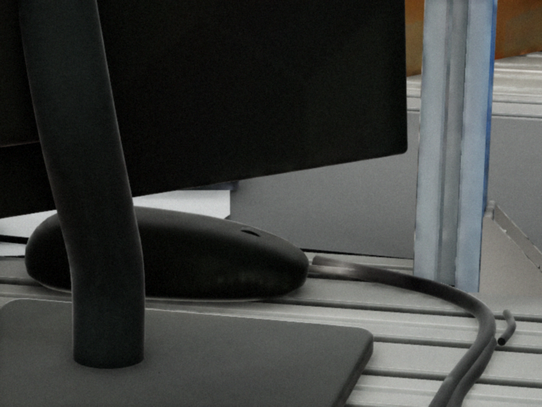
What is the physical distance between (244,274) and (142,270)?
11.1 centimetres

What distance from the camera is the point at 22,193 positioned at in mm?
723

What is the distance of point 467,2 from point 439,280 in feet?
0.42

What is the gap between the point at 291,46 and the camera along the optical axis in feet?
2.56

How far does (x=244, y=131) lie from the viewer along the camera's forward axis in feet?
2.54

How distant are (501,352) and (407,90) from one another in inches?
20.15

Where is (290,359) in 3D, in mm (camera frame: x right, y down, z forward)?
(7, 60, 766)

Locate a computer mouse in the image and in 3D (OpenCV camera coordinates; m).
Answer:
(225,258), at (-0.020, 0.024, 0.856)

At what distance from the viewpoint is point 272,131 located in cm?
78.4

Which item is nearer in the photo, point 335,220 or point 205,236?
point 205,236

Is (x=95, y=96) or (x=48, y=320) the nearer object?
(x=95, y=96)

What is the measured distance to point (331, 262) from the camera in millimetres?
902

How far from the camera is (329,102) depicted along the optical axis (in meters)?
0.80

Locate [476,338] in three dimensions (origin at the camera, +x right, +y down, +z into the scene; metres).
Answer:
(0.083, 0.055, 0.803)

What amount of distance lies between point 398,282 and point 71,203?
0.726 ft

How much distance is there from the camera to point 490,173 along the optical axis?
1.09m

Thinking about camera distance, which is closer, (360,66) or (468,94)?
(360,66)

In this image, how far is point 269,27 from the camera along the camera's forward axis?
0.77m
